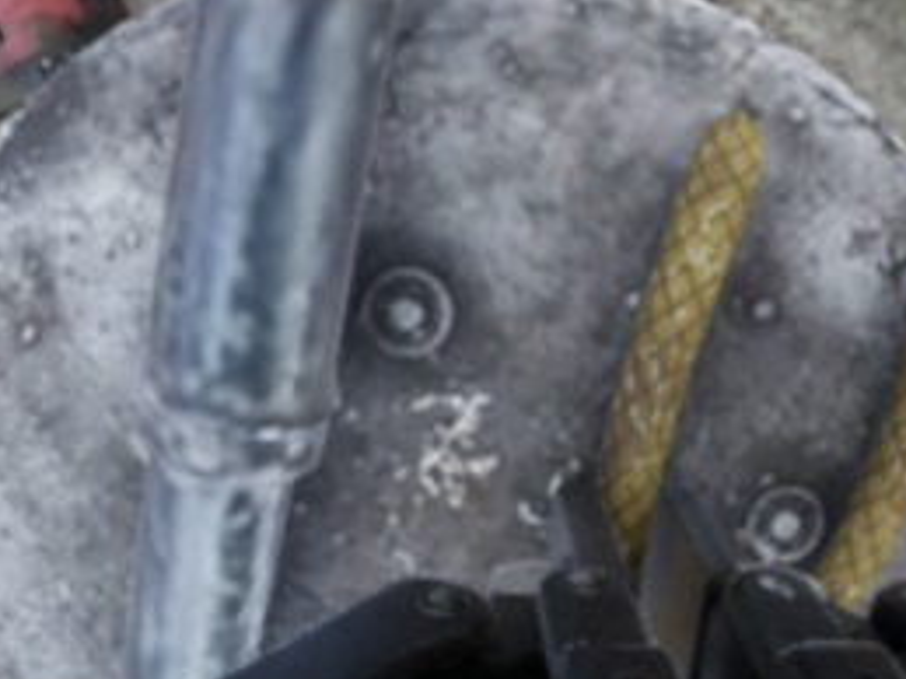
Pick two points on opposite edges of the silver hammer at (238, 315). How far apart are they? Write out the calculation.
Physical size ≈ 2.8 cm
Opposite edges: (150, 301), (342, 332)
Apparent size = √((342 - 150)² + (332 - 301)²) = 194 px
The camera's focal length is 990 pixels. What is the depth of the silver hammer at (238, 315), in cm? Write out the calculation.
Depth = focal length × physical size / apparent size = 990 × 2.8 / 194 = 14.3 cm
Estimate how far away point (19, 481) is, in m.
0.173
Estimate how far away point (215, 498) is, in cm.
14.2
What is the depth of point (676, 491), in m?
0.158
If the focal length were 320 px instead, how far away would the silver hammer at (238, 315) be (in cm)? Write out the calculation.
Depth = focal length × physical size / apparent size = 320 × 2.8 / 194 = 4.6 cm
